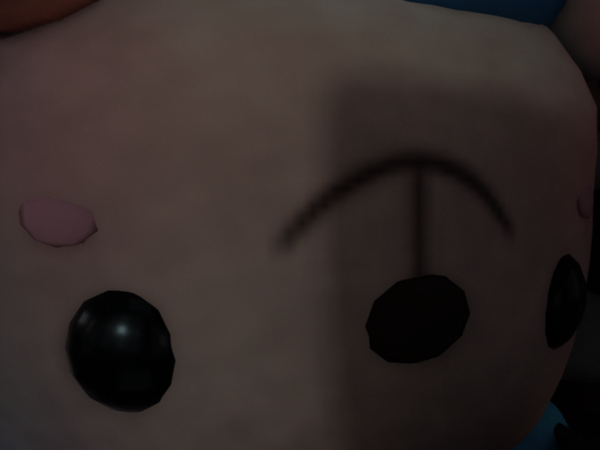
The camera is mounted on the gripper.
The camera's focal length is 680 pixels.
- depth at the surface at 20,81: 0.070 metres.
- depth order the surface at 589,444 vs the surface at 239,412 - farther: The surface at 589,444.
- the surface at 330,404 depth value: 0.071 metres.
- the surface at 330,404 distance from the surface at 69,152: 0.037 metres.
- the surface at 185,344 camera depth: 0.069 metres.
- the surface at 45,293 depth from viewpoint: 0.071 metres.
